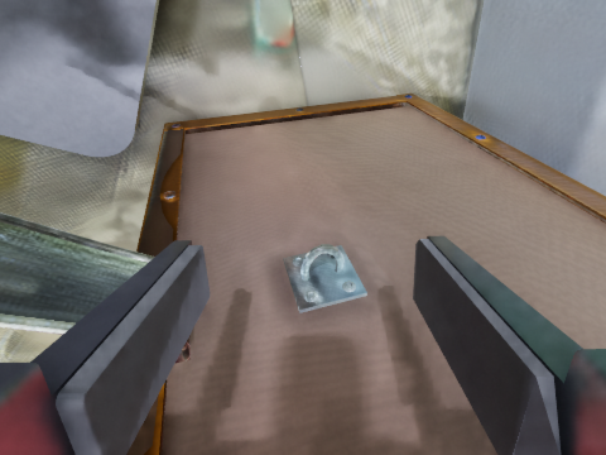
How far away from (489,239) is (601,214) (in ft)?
0.212

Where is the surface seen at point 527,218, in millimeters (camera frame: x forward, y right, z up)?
(159, 117, 5)

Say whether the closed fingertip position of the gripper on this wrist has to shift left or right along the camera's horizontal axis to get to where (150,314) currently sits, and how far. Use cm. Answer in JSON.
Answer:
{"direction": "left", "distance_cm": 2.6}

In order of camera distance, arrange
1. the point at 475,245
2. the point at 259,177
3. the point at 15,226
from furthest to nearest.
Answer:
the point at 259,177, the point at 475,245, the point at 15,226

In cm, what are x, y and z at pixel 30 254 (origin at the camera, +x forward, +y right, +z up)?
(10.0, -8.3, -0.8)

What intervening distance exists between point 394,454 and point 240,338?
0.196 ft

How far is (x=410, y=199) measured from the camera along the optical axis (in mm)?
178

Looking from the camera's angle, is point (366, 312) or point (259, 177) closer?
point (366, 312)

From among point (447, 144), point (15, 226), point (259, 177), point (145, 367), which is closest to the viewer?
point (145, 367)

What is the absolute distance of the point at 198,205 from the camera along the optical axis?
183 mm

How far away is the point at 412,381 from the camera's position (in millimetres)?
98

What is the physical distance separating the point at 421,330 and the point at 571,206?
0.125 metres

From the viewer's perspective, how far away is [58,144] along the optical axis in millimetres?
249

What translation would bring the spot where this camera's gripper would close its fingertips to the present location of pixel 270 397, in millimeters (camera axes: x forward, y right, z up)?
(20, -12, -42)

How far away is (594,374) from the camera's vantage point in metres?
0.030

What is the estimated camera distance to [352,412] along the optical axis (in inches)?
3.63

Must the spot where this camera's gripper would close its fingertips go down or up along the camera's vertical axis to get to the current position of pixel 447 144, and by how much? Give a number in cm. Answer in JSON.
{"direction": "up", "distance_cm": 7.2}

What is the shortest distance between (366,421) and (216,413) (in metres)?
0.044

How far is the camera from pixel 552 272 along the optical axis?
13.0 centimetres

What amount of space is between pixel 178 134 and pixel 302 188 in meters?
0.133

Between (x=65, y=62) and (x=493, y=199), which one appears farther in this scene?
(x=65, y=62)

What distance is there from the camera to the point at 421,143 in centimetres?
23.5

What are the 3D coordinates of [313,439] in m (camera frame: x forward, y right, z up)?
(0.088, 0.003, -0.059)

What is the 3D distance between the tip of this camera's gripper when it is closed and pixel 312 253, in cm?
4.6

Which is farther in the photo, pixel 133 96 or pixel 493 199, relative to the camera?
pixel 133 96

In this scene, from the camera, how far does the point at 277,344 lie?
0.364 ft

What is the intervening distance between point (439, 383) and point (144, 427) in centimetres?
8.8
